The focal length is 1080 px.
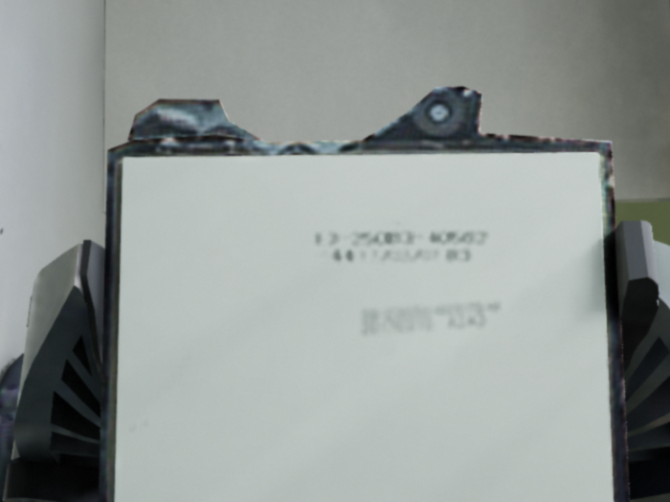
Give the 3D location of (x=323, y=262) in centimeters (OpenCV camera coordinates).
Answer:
(-0.1, 0.2, 14.6)

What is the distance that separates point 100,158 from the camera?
2.332 ft

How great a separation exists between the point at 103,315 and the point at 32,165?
1.448 feet

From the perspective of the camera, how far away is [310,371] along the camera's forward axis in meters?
0.144

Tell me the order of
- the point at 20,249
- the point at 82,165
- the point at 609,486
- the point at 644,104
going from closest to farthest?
the point at 609,486
the point at 20,249
the point at 82,165
the point at 644,104

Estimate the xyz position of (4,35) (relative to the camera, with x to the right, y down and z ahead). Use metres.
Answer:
(-0.160, -0.104, 0.529)

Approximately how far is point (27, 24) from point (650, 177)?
1.314ft

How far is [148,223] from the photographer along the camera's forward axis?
148 millimetres

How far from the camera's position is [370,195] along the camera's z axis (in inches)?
5.77

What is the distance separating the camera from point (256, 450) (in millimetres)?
143

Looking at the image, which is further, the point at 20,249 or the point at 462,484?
the point at 20,249

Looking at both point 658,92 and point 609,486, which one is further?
point 658,92

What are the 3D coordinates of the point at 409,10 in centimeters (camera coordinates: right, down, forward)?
(5.0, -16.3, 72.4)

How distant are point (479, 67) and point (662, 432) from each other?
0.557 metres

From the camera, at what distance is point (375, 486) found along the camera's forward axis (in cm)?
14.2

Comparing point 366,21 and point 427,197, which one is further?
point 366,21

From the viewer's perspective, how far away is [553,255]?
0.145 metres

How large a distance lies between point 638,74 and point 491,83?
3.94 inches

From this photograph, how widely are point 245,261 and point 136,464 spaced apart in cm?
3.0

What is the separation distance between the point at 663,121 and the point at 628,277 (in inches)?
23.90

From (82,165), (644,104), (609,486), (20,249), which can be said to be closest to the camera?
(609,486)

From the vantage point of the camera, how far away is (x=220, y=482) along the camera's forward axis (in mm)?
143

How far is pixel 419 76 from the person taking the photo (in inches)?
28.27
